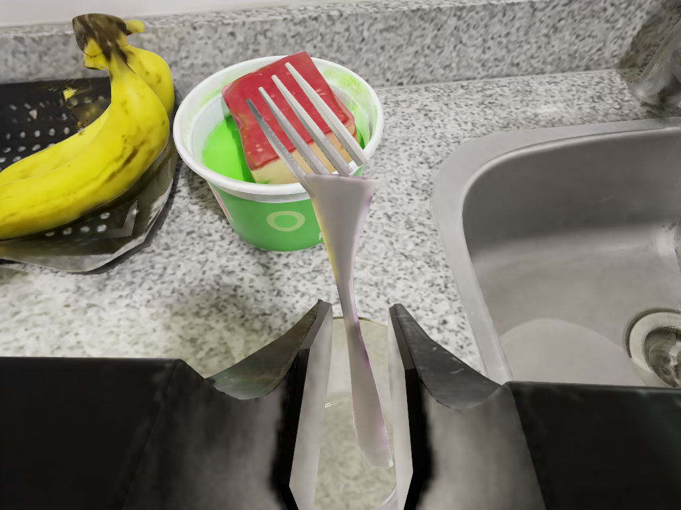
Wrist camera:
The camera is separated from the bananas @ (69, 195) by 12.5 inches.
The camera is separated from the point at (14, 469) by 1.2 inches.
The camera is separated from the point at (320, 388) by 4.7 inches.
